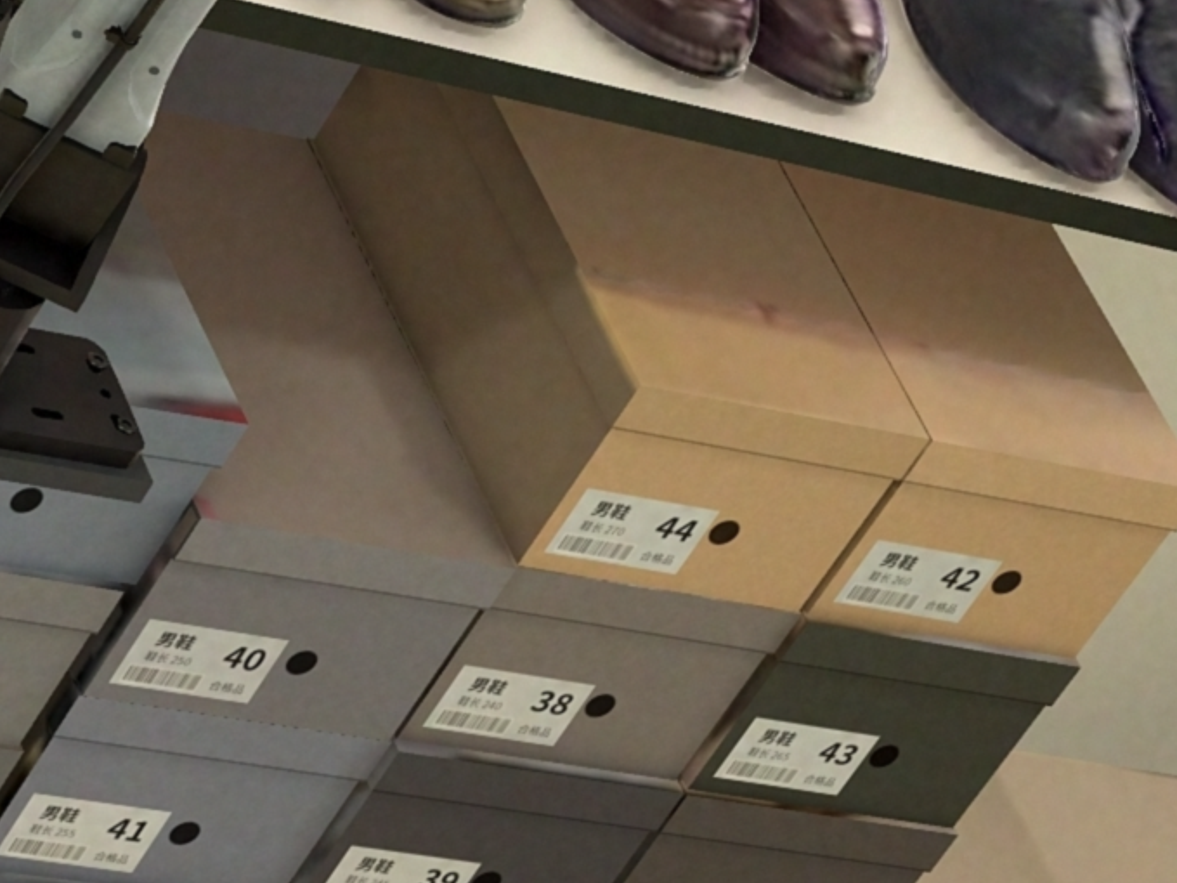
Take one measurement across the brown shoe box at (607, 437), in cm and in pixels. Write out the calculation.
True size ≈ 32.7 cm
Edges: (344, 208), (801, 606)
Apparent size = √((801 - 344)² + (606 - 208)²) = 606 px
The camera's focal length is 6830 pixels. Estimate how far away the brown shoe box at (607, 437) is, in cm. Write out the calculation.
Distance = focal length × true size / apparent size = 6830 × 32.7 / 606 = 368.5 cm
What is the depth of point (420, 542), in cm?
344.0
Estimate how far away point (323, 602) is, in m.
3.44
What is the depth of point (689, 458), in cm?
344.9
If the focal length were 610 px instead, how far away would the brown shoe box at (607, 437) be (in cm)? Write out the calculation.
Distance = focal length × true size / apparent size = 610 × 32.7 / 606 = 32.9 cm
